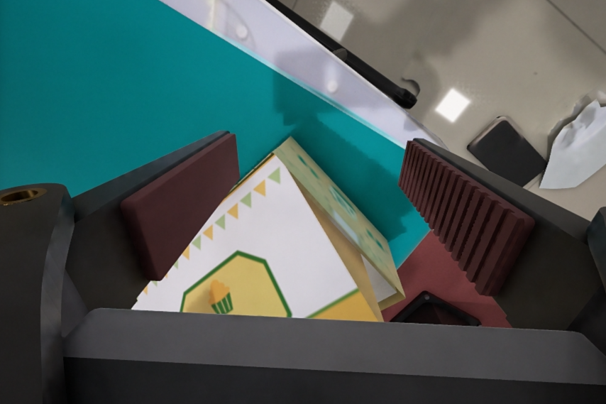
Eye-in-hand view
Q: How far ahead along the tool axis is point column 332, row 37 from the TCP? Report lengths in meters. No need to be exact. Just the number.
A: 0.41
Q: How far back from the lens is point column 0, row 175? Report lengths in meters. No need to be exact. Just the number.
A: 0.22
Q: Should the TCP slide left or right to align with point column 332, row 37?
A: right
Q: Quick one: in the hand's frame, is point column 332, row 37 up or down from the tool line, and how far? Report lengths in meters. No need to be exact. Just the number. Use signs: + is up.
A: +0.10
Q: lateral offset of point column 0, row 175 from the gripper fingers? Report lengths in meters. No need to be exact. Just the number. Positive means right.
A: -0.28
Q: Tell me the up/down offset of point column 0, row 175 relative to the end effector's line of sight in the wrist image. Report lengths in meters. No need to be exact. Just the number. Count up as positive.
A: -0.04
